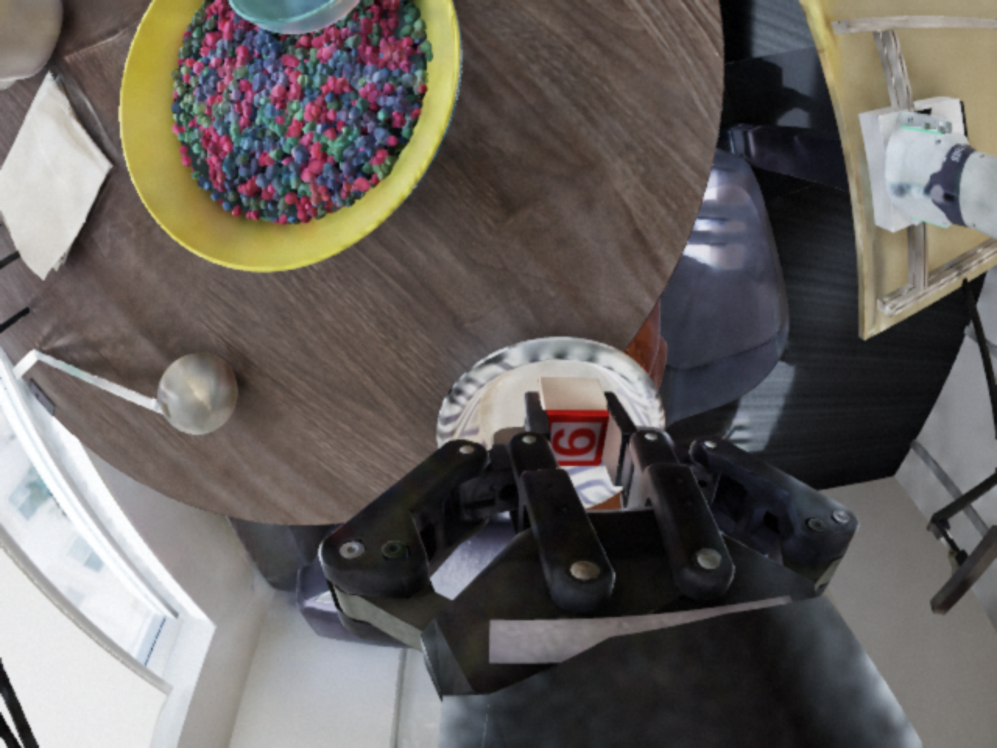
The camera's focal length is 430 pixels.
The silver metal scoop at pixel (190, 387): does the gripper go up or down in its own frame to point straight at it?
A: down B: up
A
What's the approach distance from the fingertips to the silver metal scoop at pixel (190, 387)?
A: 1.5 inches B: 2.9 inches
B
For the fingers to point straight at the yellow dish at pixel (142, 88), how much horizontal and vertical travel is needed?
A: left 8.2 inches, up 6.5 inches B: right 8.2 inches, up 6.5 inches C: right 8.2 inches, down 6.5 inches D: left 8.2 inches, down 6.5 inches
A
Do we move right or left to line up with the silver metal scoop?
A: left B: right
A
